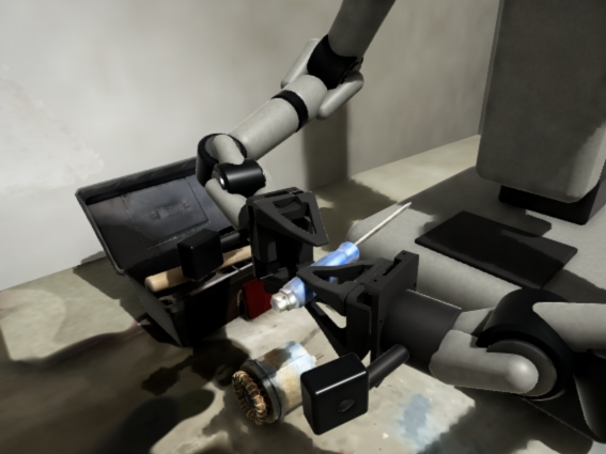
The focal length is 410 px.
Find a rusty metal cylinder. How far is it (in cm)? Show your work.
Position in the image: (279, 368)
Opposite edges: (241, 406), (309, 354)
Size in the image = sqrt((309 - 241)^2 + (406 - 354)^2) = 86 px
Real size: about 12.4 cm
Distance from the camera = focal length * real size / size in the image = 410 * 12.4 / 86 = 59.1 cm
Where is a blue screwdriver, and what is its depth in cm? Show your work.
Position in the image: (301, 296)
Opposite edges: (283, 288), (300, 307)
Size in the image = sqrt((300 - 283)^2 + (307 - 288)^2) = 25 px
Real size: about 2.3 cm
Distance from the camera = focal length * real size / size in the image = 410 * 2.3 / 25 = 37.7 cm
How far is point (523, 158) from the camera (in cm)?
60.3
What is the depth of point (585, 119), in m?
0.528
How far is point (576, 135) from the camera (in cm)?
54.2
